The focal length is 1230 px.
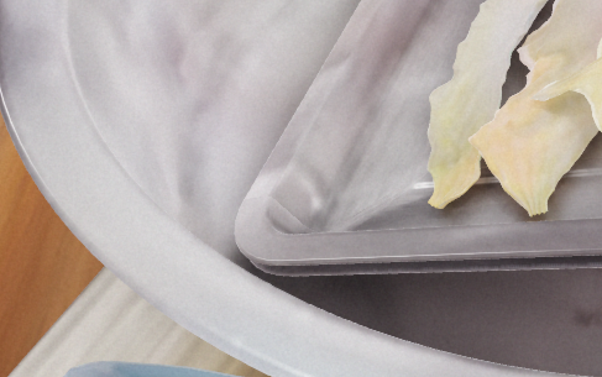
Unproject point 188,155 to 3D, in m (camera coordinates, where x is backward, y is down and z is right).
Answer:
(-0.444, -0.012, -0.041)

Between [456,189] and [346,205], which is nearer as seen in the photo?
[456,189]

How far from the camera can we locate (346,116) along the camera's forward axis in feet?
1.457

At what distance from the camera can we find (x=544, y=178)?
37.1 cm

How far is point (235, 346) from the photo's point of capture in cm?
27.6

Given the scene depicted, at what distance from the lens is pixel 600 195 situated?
1.190ft

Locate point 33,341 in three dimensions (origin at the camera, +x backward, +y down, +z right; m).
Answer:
(-0.732, 0.092, -0.160)

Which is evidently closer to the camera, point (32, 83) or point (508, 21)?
point (32, 83)

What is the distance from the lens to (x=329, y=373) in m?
0.270

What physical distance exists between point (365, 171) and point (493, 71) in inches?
2.20

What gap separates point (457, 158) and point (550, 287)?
0.169 ft

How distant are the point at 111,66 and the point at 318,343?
6.43 inches

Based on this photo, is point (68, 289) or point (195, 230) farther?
point (68, 289)

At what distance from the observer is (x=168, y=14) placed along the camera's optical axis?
0.457 meters

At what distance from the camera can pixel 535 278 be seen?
40.8cm

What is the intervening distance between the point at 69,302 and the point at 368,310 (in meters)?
0.384

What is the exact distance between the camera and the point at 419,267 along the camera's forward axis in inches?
14.13
